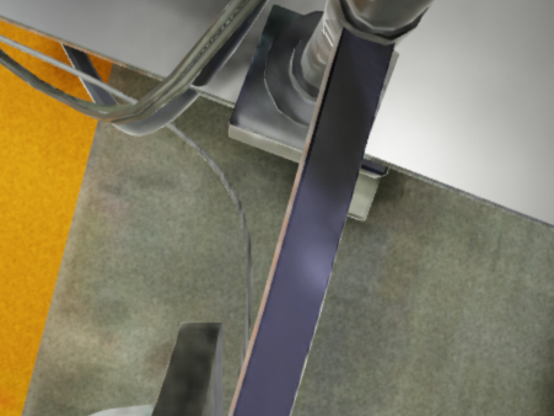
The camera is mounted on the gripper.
<question>Is point (530, 68) or point (108, 65) the nearer one? Answer in a sentence.</question>
<answer>When point (530, 68) and point (108, 65) are compared by distance to the camera, the closer is point (530, 68).</answer>
<question>From point (530, 68), how far is point (74, 309)? Roughly is fine. Answer in a sentence.</question>
<answer>The direct distance between point (530, 68) and point (74, 309) works out to 3 feet.</answer>
<question>From point (5, 148), how far is point (202, 214)? Roughly is fine. Answer in a sentence.</question>
<answer>Point (202, 214) lies at a distance from point (5, 148) of about 1 foot.</answer>
<question>What depth would a depth sensor at the camera report for point (5, 148)? Roughly is fine. Answer in a sentence.</question>
<answer>The estimated depth of point (5, 148) from the camera is 4 feet.</answer>
<question>What's the distance from my viewpoint to point (539, 271)? Roughly is fine. Answer in a sentence.</question>
<answer>Point (539, 271) sits 5 feet from the camera.</answer>
<question>Is point (413, 248) more distant from the camera than 7.9 feet? True or false?</question>
<answer>False</answer>
<question>How much distance separates the camera from point (74, 309)? Roughly is fine. Answer in a sentence.</question>
<answer>Measured from the camera, point (74, 309) is 4 feet away.</answer>
<question>What depth does the camera see point (202, 214) at? Roughly is fine. Answer in a sentence.</question>
<answer>The range from the camera to point (202, 214) is 4 feet.</answer>
